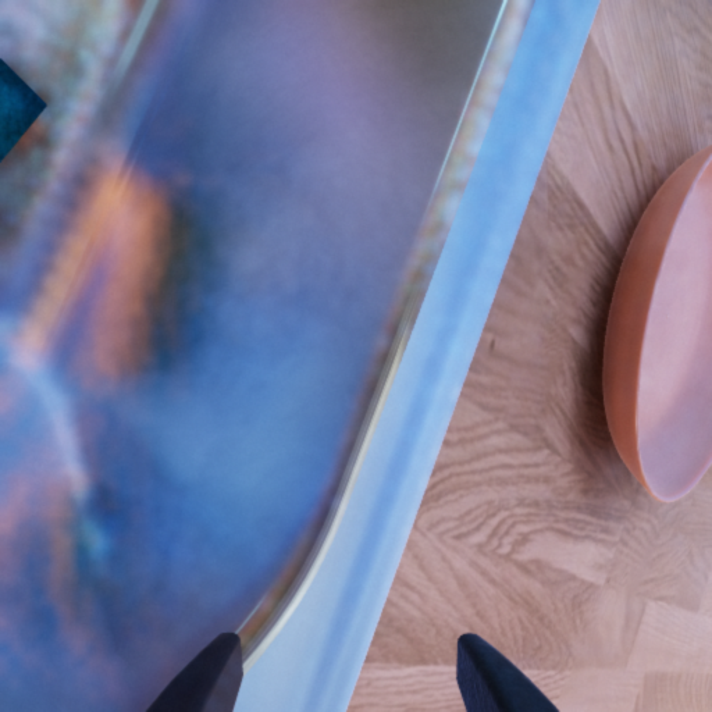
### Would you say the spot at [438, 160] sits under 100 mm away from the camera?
Nope.

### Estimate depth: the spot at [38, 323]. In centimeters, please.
31.1 cm.

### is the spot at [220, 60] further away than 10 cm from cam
Yep.

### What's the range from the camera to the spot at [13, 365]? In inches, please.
12.2 in.

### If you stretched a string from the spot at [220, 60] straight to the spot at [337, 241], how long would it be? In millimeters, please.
117 mm.

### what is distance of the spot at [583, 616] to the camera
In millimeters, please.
423 mm.

